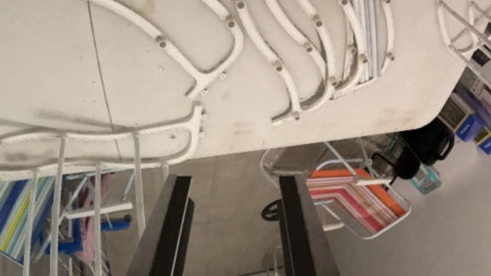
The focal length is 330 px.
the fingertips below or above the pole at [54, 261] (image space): above
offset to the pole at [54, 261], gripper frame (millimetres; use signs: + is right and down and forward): (-276, 254, 141)
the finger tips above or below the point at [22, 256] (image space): above
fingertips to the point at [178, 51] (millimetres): 414
